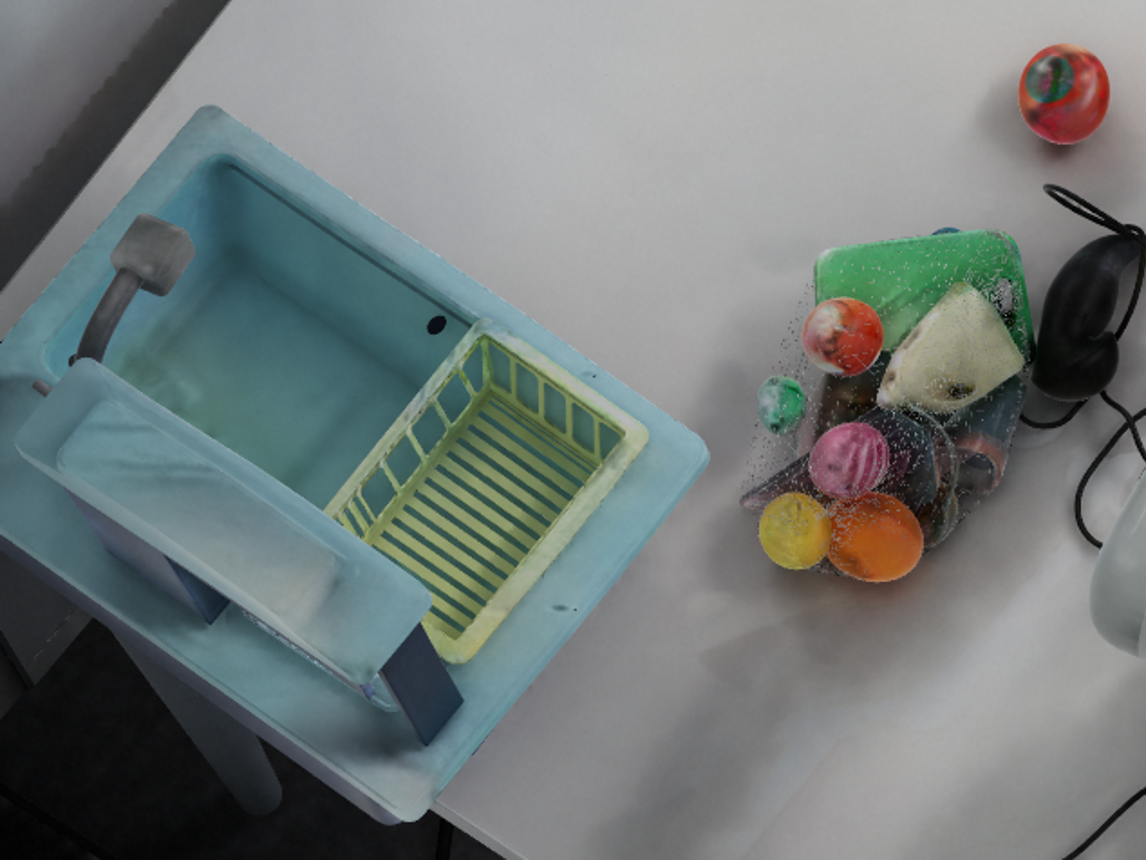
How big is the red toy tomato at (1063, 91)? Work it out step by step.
Real span ≈ 6.2 cm
Opposite edges: (1063, 43), (1063, 144)
Apparent span = 144 − 43 = 101 px
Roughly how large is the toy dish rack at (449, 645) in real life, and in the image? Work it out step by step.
Real span ≈ 15.5 cm
Opposite edges: (410, 570), (569, 374)
Apparent span = √((569 − 410)² + (570 − 374)²) = 252 px
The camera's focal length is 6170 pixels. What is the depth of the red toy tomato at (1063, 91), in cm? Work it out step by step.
Depth = focal length × real span / apparent span = 6170 × 6.2 / 101 = 378.8 cm
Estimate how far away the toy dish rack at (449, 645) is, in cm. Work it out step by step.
Depth = focal length × real span / apparent span = 6170 × 15.5 / 252 = 379.5 cm
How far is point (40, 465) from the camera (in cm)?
346.6
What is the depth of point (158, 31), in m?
4.005
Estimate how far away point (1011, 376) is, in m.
3.715
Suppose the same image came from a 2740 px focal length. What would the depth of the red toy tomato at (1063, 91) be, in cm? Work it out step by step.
Depth = focal length × real span / apparent span = 2740 × 6.2 / 101 = 168.2 cm
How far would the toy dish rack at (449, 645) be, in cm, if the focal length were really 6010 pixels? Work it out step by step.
Depth = focal length × real span / apparent span = 6010 × 15.5 / 252 = 369.7 cm
